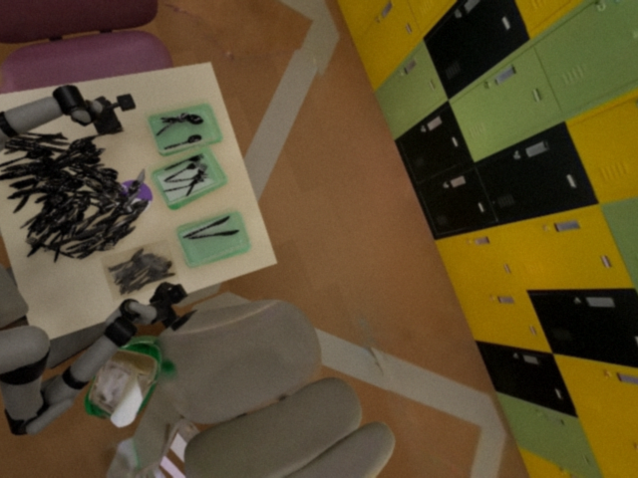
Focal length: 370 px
Which is nearer in depth, the spot at pixel <245, 353> or the clear tray at <214, 166>?
a: the clear tray at <214, 166>
b: the spot at pixel <245, 353>
Answer: a: the clear tray at <214, 166>
Which is at a greater distance from the camera, the spot at pixel <20, 182> or the spot at pixel <159, 372>?
a: the spot at pixel <159, 372>
b: the spot at pixel <20, 182>
Answer: a: the spot at pixel <159, 372>
The spot at pixel <31, 152> vs the spot at pixel <205, 322>: is the first one nearer the camera?
a: Yes
b: No
Answer: a: Yes
Give me the range from the camera to the spot at pixel <354, 427>.
a: 2.62 metres
b: 1.32 metres
Answer: b: 1.32 metres
What's the range from the camera to the spot at pixel <216, 428>?
a: 1.42 metres
b: 0.77 metres
Answer: a: 1.42 metres
